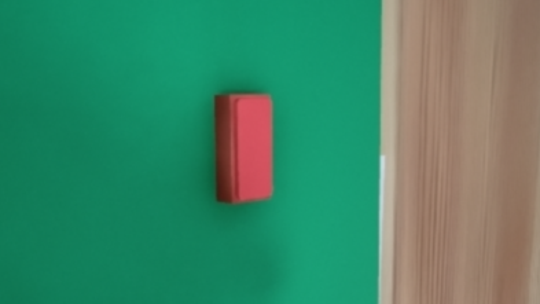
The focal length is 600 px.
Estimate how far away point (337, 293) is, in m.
0.23
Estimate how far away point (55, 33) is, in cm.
14.4
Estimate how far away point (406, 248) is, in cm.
27.1
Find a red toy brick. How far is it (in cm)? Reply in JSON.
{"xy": [238, 114], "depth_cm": 17.2}
